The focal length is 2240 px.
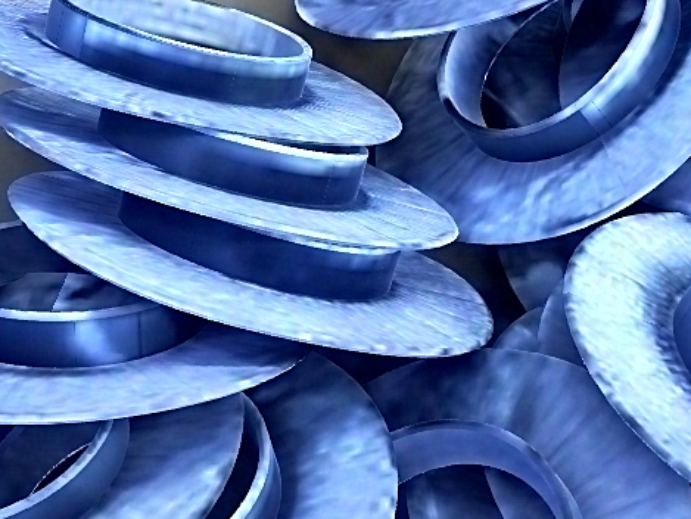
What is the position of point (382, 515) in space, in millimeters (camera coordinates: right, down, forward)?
(8, 58, 509)

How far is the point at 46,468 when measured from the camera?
1.784 feet

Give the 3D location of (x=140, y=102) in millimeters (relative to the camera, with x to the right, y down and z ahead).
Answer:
(-50, -39, 549)

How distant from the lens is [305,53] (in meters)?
0.59

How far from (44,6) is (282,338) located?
152mm

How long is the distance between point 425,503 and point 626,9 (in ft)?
0.56

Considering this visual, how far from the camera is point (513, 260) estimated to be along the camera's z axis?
63.0 centimetres

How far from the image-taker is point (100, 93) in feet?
1.80

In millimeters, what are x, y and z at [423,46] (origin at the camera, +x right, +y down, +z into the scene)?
(23, -63, 664)

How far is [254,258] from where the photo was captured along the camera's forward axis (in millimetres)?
531

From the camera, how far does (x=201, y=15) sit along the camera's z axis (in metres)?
0.63

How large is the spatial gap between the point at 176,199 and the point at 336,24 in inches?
5.26

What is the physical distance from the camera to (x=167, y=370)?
1.688 feet

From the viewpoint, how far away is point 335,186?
565 mm

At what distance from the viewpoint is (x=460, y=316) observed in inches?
22.14
